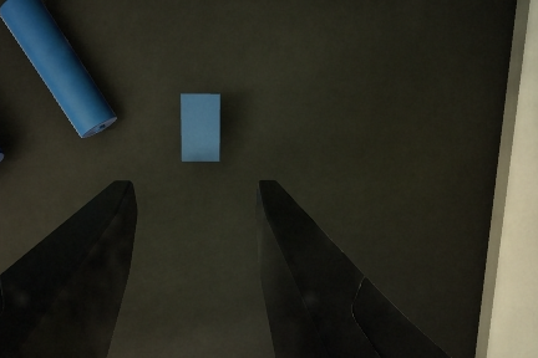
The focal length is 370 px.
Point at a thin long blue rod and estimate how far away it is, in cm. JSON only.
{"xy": [94, 112], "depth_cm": 12.7}
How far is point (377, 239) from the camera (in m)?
0.148
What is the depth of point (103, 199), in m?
0.075
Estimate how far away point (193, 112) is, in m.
0.115
